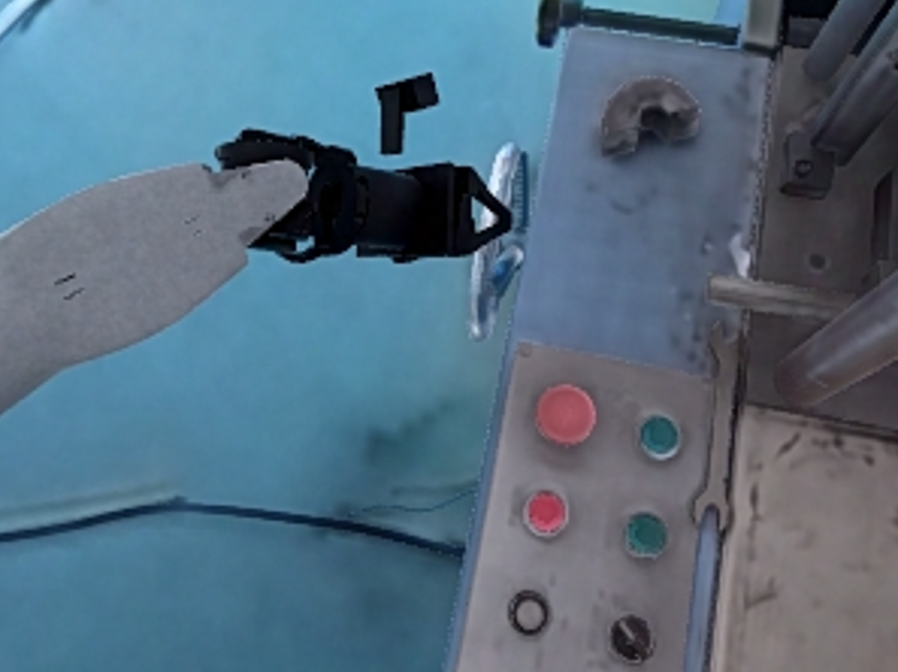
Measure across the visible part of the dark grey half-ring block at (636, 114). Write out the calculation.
True span ≈ 7.2 cm
Edge pixels: (602, 123), (695, 100)
Span in the image = √((695 − 602)² + (123 − 100)²) = 96 px
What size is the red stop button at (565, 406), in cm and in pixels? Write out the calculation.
True span ≈ 4.0 cm
Edge pixels: (565, 384), (565, 444)
Span in the image = 444 − 384 = 60 px
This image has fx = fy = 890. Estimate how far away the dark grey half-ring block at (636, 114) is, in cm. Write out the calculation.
Depth = focal length × true span / span in the image = 890 × 7.2 / 96 = 66.8 cm
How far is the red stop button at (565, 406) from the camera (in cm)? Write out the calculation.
Depth = focal length × true span / span in the image = 890 × 4.0 / 60 = 59.3 cm
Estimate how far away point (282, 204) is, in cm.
54.4
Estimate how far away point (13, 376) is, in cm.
47.9
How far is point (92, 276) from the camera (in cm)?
49.1
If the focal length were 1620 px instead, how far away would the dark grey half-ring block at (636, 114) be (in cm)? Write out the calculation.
Depth = focal length × true span / span in the image = 1620 × 7.2 / 96 = 121.5 cm
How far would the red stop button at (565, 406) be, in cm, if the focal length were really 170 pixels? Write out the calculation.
Depth = focal length × true span / span in the image = 170 × 4.0 / 60 = 11.3 cm
